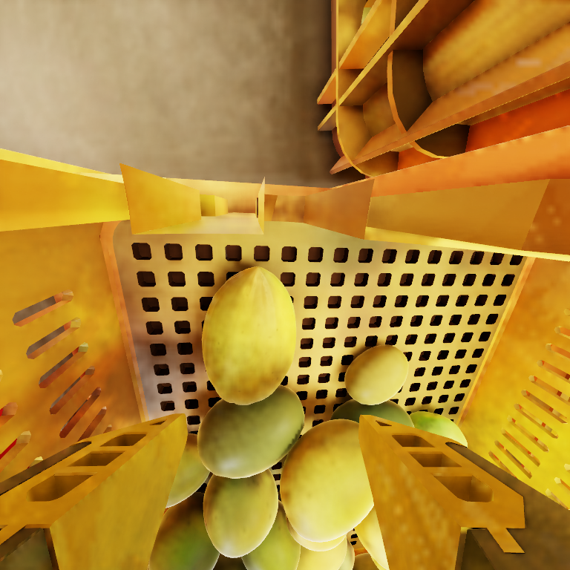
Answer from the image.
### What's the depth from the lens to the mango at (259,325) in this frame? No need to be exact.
4 inches

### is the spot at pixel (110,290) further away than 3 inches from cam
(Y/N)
Y

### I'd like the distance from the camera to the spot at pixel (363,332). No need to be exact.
7 inches

